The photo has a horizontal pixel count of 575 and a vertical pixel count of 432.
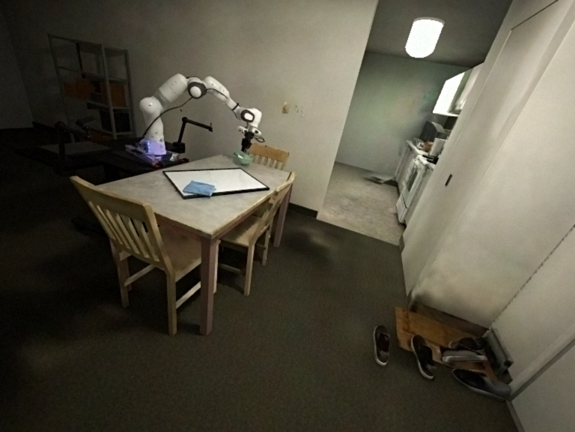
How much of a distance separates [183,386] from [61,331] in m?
0.77

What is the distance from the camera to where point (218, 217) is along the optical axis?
3.966 ft

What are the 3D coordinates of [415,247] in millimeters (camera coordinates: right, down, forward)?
(1217, 294, 2257)

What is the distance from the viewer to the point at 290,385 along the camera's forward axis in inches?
50.38

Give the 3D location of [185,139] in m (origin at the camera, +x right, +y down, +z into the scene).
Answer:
(-1.449, -1.088, 3.376)

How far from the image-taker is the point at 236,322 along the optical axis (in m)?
1.56

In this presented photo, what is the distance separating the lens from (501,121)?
4.818 ft

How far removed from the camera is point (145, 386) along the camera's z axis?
116.0 centimetres

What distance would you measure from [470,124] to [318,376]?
86.55 inches

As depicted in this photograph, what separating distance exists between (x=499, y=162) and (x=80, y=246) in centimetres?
299.1

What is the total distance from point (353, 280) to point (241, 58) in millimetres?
2680

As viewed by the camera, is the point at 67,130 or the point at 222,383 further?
the point at 67,130

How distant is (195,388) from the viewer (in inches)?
46.90

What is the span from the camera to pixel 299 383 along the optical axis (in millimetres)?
1298

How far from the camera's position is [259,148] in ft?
7.50

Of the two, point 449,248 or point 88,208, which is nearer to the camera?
point 449,248

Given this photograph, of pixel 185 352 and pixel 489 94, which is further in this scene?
pixel 489 94
